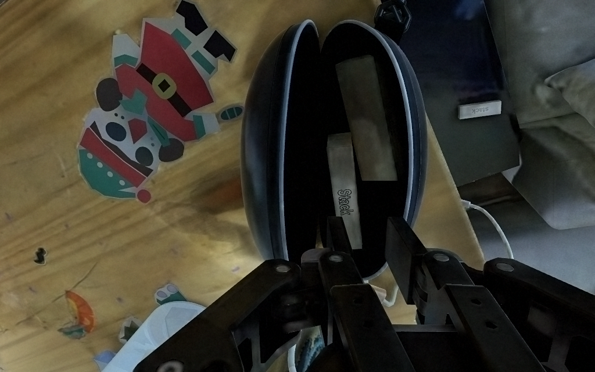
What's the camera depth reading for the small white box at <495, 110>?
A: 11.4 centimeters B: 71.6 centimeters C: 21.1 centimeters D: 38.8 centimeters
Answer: B
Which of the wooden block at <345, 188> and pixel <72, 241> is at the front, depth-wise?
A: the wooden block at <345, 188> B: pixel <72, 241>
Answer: A
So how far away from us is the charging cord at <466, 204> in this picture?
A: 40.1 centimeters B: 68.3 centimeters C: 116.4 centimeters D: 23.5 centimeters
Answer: A
